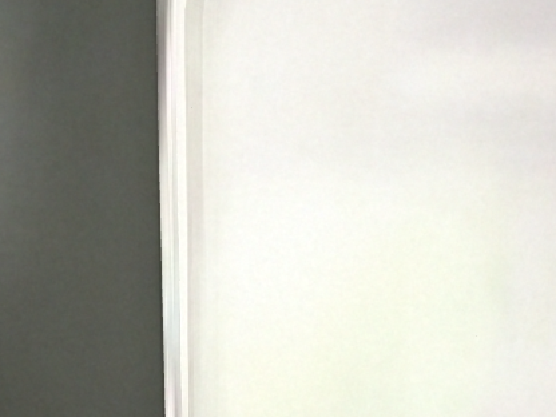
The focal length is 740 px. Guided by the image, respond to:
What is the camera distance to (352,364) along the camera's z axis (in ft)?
0.756

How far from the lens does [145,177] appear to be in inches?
7.94

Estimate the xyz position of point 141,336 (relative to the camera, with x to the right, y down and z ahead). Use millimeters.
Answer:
(-40, 37, 214)

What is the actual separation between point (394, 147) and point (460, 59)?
30 millimetres

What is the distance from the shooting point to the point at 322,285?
22.1cm

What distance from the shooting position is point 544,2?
21.4cm

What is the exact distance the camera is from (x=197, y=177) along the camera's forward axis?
202 mm

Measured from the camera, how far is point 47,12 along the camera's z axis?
18.4 centimetres

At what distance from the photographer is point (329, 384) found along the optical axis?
9.08 inches

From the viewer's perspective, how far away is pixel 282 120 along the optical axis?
20.5 centimetres

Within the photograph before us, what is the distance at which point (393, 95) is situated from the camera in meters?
0.211

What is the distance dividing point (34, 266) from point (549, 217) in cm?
15.3

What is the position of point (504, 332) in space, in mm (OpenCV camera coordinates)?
(70, 38, 241)

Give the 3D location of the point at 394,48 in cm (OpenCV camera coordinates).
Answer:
(3.1, -4.4, 20.7)

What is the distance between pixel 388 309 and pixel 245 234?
0.168 feet
